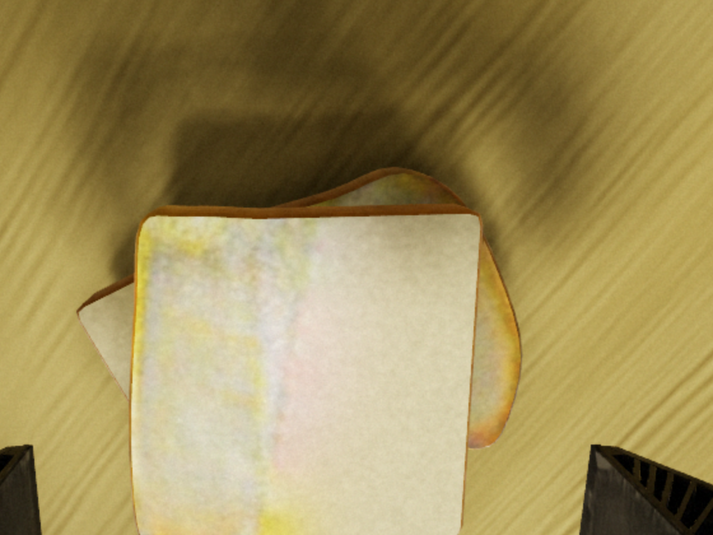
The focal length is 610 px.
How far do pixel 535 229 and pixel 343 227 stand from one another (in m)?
0.081

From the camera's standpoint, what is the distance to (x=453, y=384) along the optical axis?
0.546 ft

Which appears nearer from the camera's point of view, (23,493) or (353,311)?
(23,493)

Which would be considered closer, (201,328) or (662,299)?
(201,328)

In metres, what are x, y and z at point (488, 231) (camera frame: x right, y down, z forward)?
(0.041, -0.011, 0.206)

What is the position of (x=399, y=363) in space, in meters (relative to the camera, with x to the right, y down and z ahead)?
(0.011, 0.026, 0.163)

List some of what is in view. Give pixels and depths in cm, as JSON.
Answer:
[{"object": "bread slice", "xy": [265, 378], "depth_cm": 15.9}]

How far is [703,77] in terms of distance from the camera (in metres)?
0.204

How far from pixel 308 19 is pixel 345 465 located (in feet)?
0.422

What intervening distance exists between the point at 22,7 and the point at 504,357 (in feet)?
0.567

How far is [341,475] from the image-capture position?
0.552 feet

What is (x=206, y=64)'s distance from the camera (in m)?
0.184

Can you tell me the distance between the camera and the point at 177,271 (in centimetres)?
15.1

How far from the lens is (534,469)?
22.7 cm

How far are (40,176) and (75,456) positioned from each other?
9.8cm

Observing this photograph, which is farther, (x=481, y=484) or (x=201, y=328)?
(x=481, y=484)

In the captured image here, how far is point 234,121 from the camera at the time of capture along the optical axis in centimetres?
18.8

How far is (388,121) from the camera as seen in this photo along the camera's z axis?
19.4cm
